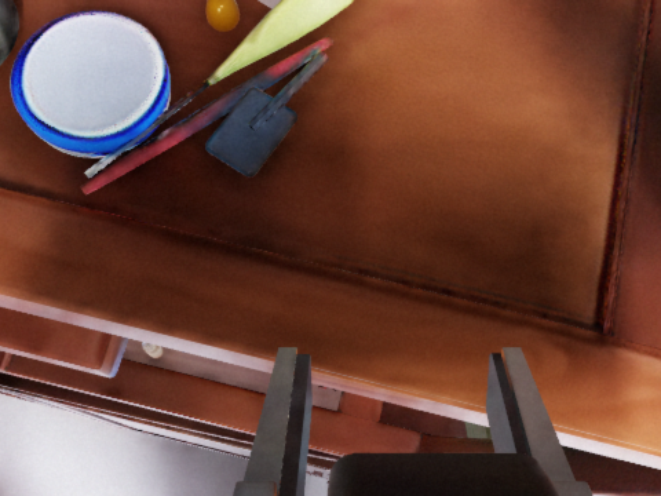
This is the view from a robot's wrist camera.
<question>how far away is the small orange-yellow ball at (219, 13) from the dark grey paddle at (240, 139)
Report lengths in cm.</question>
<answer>The distance is about 4cm.</answer>
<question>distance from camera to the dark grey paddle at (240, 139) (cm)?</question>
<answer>About 23cm from the camera.</answer>
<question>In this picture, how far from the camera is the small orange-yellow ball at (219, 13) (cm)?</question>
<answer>About 24cm from the camera.</answer>
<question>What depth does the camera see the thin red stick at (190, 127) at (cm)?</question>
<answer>It's about 23cm away.</answer>
